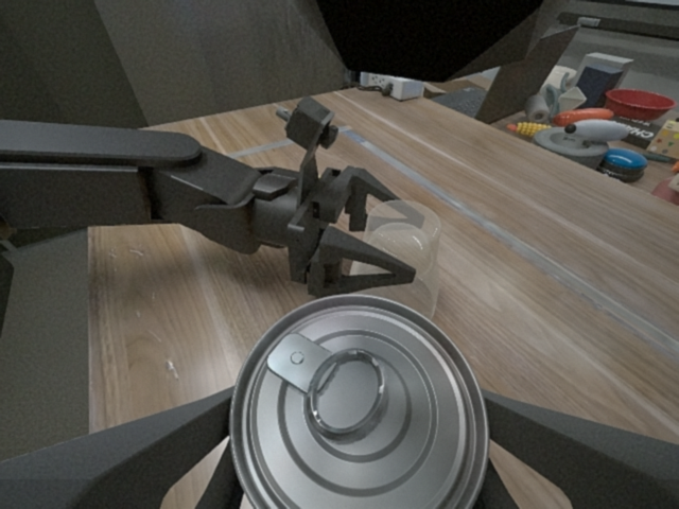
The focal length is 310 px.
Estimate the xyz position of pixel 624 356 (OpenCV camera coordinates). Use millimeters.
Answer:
(260, 93, 280)

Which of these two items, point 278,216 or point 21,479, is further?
point 278,216

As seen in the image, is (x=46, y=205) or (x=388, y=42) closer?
(x=388, y=42)

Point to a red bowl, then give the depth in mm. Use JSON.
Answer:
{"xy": [628, 106], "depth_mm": 797}

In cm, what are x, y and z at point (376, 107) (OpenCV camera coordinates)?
(8.7, -34.8, 72.6)

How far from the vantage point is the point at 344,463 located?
0.240 feet

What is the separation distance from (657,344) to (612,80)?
91.0 centimetres

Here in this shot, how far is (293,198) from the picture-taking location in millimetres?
264

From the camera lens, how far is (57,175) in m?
0.233

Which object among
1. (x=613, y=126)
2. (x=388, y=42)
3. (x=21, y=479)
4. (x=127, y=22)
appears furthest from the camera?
(x=127, y=22)

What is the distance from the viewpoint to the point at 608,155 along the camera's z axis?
2.092 ft

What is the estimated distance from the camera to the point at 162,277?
350mm

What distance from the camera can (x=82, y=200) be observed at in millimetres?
254

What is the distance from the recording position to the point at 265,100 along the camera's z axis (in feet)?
5.906

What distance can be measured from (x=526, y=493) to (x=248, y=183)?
321mm

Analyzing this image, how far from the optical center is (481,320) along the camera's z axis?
307mm

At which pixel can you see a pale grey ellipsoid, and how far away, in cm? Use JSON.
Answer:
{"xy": [601, 132], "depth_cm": 62.1}

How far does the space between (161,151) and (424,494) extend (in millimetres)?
293

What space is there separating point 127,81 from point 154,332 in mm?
1687
